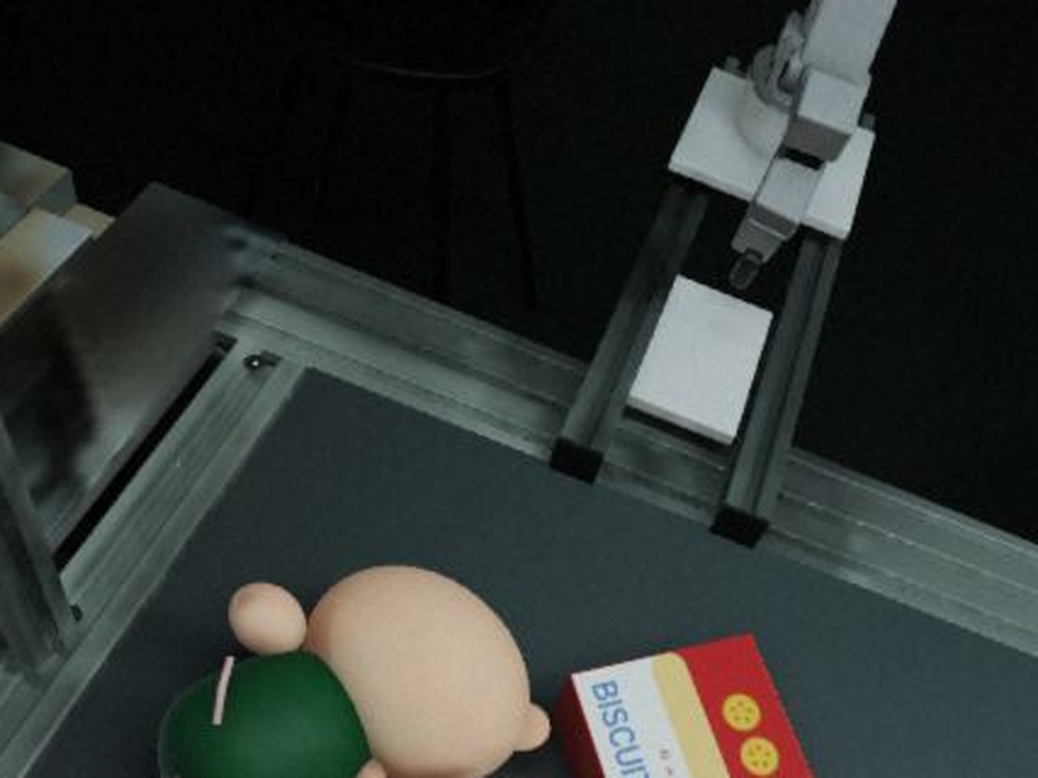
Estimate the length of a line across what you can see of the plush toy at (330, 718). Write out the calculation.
Physical size ≈ 15.7 cm
Edges: (158, 742), (529, 691)
Size in pixels = √((529 − 158)² + (742 − 691)²) = 374 px
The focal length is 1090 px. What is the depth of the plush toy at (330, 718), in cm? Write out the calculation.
Distance from the camera = focal length × physical size ÷ size in pixels = 1090 × 15.7 ÷ 374 = 45.8 cm
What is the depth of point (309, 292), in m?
0.700
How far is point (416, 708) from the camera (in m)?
0.469
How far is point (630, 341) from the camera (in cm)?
71.8
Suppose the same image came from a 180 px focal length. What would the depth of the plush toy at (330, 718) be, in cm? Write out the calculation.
Distance from the camera = focal length × physical size ÷ size in pixels = 180 × 15.7 ÷ 374 = 7.6 cm
